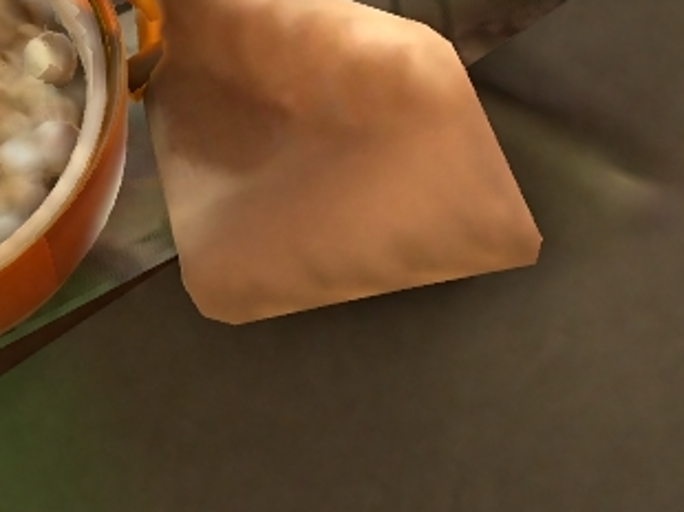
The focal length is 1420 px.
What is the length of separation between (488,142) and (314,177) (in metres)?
0.045

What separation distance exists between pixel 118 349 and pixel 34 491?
0.042 metres

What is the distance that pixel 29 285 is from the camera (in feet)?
1.208

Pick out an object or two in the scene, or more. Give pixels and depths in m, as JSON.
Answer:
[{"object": "orange food container", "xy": [67, 230], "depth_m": 0.361}]

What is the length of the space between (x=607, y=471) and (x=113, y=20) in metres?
0.173

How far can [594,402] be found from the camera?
0.367m

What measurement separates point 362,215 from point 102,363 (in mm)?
89

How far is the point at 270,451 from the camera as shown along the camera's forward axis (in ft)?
1.247

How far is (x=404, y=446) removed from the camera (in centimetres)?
37.4

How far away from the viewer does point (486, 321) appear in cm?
37.6

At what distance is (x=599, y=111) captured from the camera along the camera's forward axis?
0.381 metres

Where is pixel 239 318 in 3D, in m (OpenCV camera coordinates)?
(-0.025, 0.015, 0.353)

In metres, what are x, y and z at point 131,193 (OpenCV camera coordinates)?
(-0.063, -0.019, 0.431)

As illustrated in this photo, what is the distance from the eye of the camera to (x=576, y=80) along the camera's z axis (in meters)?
0.383

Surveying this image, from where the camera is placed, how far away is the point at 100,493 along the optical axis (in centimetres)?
38.7
